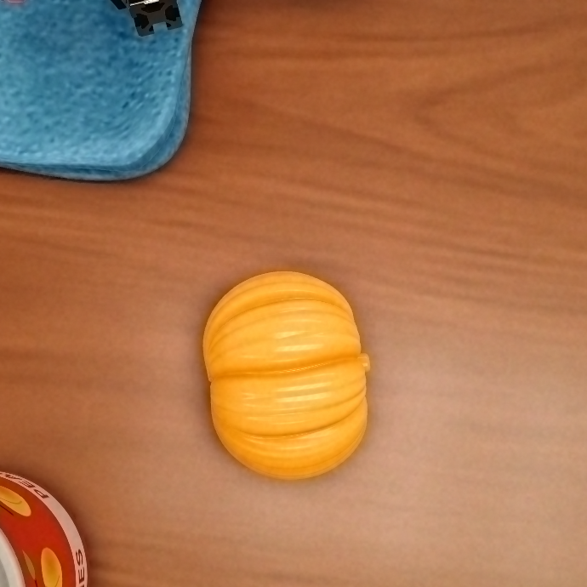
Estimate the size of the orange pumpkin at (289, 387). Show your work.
True size ≈ 5.9 cm
Endpoints: (274, 272), (302, 478)
Size in the image = √((302 − 274)² + (478 − 272)²) = 208 px
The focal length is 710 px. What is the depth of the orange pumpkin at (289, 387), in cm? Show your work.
Depth = focal length × true size / size in the image = 710 × 5.9 / 208 = 20.1 cm
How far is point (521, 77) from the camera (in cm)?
23.0
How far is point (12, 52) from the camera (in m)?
0.224
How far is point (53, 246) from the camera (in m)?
0.226
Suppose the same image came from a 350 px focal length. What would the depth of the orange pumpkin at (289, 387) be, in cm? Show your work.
Depth = focal length × true size / size in the image = 350 × 5.9 / 208 = 9.9 cm
